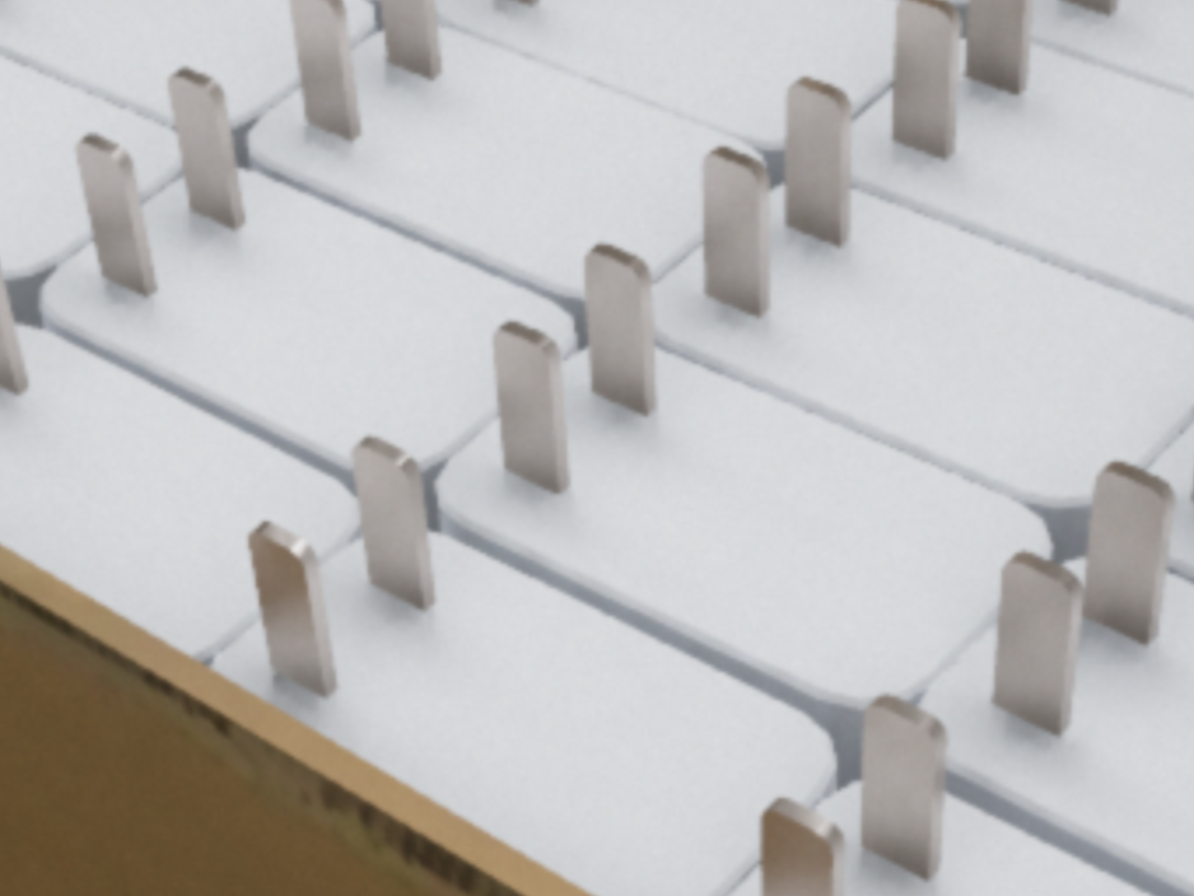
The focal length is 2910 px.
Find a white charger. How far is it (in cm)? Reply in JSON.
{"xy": [800, 253], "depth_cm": 27.2}
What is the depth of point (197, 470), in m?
0.261
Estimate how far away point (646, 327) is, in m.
0.252
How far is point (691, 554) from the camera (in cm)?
24.6
